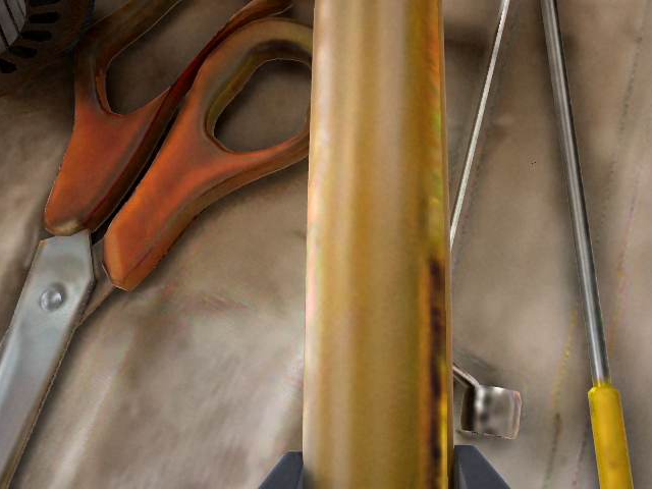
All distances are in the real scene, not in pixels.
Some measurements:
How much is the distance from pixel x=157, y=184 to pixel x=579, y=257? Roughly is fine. 0.14 metres.
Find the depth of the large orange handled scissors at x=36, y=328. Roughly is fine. 0.24 metres.
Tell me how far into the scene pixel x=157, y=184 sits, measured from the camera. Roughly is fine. 0.24 metres.
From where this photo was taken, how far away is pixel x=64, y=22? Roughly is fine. 0.24 metres.
